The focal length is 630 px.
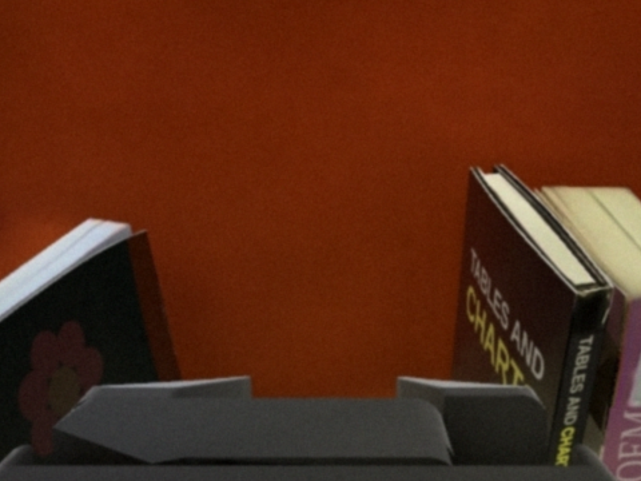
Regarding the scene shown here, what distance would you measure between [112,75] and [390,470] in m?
0.332

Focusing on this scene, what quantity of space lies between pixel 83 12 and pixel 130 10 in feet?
0.083

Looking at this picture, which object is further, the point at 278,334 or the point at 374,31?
the point at 278,334

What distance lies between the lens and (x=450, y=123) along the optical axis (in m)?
0.406

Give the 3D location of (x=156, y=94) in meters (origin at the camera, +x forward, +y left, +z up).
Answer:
(0.381, 0.097, 0.087)

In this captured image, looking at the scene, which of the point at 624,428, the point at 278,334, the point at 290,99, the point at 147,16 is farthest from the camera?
the point at 278,334

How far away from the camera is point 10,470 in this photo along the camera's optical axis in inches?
3.96

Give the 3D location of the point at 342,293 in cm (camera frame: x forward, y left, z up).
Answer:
(45.8, -1.6, -3.8)

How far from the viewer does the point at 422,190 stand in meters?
0.426

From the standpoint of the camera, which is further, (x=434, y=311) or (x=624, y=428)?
(x=434, y=311)

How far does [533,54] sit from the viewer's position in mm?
390

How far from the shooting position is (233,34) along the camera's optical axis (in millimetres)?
369

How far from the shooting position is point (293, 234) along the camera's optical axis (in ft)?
1.418

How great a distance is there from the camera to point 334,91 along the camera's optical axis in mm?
390

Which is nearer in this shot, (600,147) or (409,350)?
(600,147)

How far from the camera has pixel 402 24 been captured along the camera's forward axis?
37.5 cm

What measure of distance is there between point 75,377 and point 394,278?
22.7 centimetres

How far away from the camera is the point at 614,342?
0.293 meters

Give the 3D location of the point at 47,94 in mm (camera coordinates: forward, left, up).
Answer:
(375, 158, 85)

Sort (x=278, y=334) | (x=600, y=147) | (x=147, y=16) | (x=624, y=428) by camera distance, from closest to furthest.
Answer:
(x=624, y=428), (x=147, y=16), (x=600, y=147), (x=278, y=334)

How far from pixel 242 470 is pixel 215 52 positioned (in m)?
0.314

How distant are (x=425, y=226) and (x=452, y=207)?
22 mm

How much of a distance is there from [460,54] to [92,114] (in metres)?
0.225
